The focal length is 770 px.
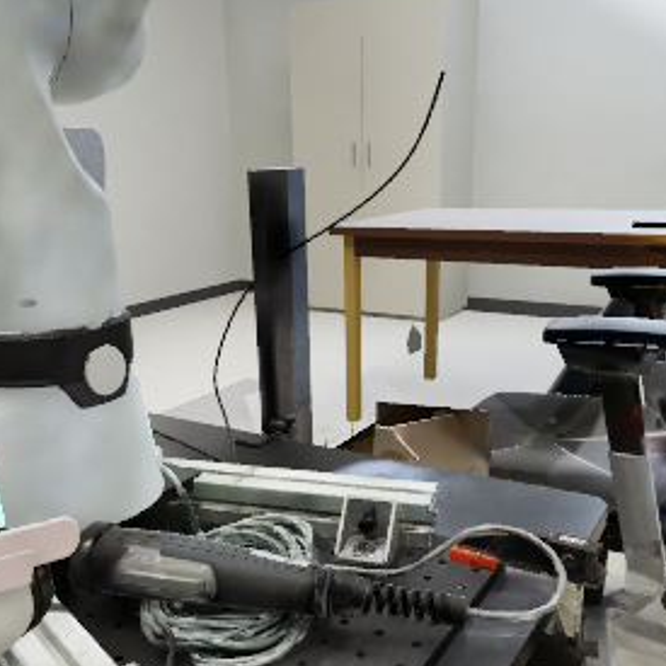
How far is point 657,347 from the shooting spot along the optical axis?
1061 mm

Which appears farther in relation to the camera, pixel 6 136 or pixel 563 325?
pixel 563 325

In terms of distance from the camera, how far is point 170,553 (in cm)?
46.4

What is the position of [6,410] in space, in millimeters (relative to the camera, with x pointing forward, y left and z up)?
(499, 217, -51)

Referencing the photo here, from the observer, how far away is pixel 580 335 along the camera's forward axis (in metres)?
1.104

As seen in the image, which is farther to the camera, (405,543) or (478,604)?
(405,543)

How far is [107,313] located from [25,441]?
0.337 feet

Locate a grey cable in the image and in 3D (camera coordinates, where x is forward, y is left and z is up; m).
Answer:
(226, 630), at (0.449, 0.065, -0.182)

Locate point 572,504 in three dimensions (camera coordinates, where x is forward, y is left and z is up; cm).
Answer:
(66.6, -20.8, -15.0)

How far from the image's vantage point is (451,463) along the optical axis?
1077 mm

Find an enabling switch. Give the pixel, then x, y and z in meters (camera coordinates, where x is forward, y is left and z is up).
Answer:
(131, 563), at (0.461, 0.126, -0.143)

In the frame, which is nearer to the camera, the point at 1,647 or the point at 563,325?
the point at 1,647

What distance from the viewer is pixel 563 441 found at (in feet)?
4.743

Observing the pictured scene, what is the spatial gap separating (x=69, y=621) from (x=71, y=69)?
342 mm

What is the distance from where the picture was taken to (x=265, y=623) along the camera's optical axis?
0.455 metres

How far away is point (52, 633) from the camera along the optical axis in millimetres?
404

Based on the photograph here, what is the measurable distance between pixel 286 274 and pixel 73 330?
0.384 m

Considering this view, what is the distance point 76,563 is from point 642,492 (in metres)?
0.905

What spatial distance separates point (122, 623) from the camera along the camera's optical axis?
47.5 centimetres
